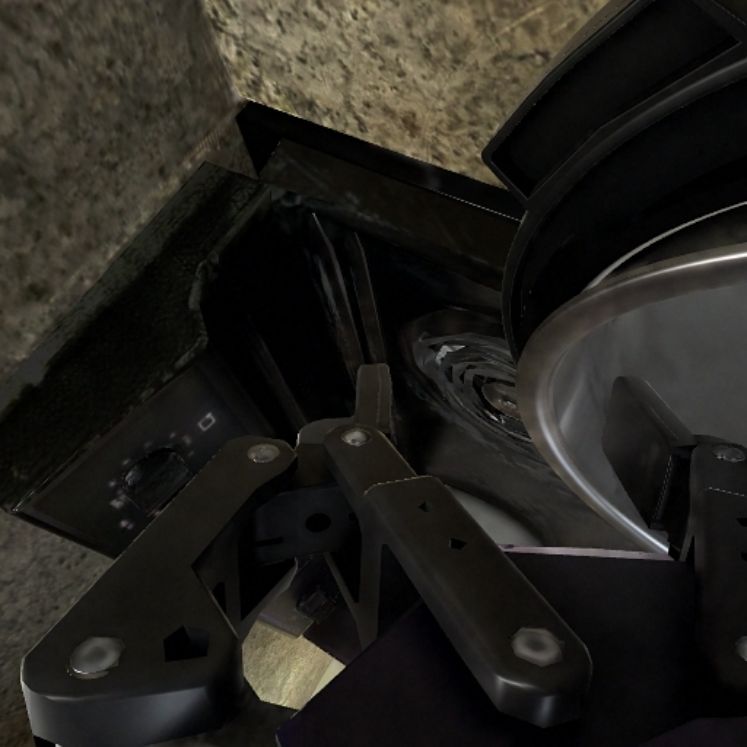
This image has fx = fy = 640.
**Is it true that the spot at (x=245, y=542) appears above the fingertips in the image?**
no

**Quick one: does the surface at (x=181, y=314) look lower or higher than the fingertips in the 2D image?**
higher

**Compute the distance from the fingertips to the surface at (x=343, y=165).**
approx. 35.2 cm

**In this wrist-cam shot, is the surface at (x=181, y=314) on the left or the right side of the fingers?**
left

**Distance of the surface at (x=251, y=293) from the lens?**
approx. 51.7 cm

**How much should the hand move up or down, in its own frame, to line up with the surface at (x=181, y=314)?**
6.2 cm down

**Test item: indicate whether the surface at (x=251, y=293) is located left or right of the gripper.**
left

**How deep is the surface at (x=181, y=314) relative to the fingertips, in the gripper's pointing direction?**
approx. 26.2 cm

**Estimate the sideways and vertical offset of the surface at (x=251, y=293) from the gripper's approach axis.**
13.2 cm left, 7.2 cm down

